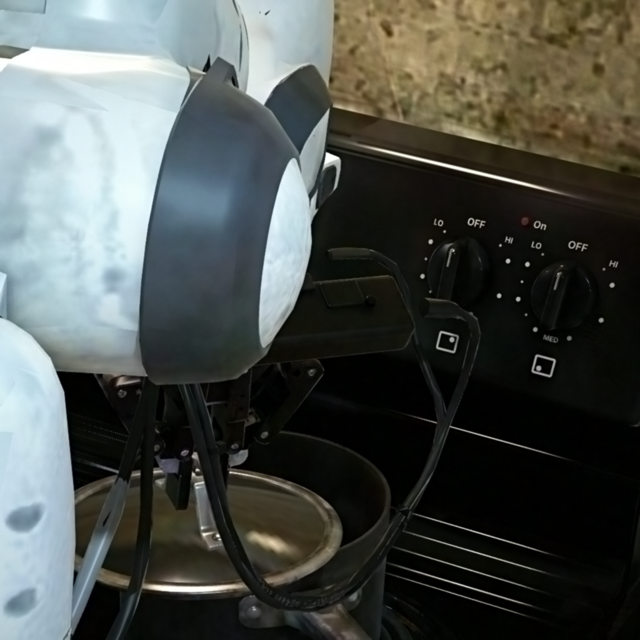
1. The stove knob located at <573, 289> — depth (cm)?
That's 172.8 centimeters.
2. in the picture how much farther away the point at <341, 371> is than the point at <112, 362>
(in cm)
That's about 100.5 centimeters.
3. Quick one: depth of the point at <54, 222> (cm)?
85.8 centimeters.
4. Give me the depth of the point at <220, 529>. (in cm)
Close to 127.8 centimeters.
5. Give the 3D distance separating the point at <49, 89> and the point at <54, 222>. (in cm)
Straight line: 5.1 centimeters.
